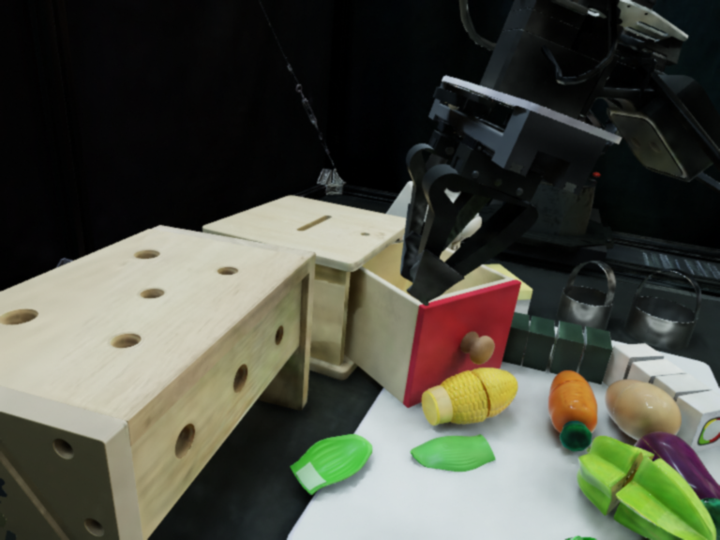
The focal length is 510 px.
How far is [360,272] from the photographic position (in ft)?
1.375

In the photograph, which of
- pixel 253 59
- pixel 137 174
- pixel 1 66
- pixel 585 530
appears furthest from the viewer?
pixel 253 59

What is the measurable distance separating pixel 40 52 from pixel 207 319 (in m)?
0.350

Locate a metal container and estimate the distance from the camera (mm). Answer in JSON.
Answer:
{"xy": [680, 324], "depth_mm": 527}

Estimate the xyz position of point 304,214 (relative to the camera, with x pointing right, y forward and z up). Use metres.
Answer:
(-0.056, 0.507, 0.056)

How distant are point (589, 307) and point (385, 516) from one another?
0.357 meters

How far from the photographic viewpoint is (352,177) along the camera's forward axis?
1.049m

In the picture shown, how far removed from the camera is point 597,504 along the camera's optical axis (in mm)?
316

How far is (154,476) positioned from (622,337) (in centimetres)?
50.8

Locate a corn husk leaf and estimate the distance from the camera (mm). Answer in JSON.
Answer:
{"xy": [446, 451], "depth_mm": 344}

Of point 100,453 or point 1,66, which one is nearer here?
point 100,453

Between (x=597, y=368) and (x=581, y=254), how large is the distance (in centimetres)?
29.7

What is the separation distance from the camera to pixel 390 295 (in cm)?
39.2

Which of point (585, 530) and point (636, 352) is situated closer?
point (585, 530)

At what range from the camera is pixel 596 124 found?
73.3cm

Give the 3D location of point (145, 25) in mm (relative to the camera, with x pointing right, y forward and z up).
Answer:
(-236, 557, 269)

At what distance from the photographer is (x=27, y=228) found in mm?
479

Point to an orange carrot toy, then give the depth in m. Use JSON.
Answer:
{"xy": [576, 408], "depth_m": 0.366}

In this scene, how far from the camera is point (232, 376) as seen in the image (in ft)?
0.895

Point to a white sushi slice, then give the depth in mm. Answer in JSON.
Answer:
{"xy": [667, 367], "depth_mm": 415}

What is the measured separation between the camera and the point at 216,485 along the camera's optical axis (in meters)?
0.323
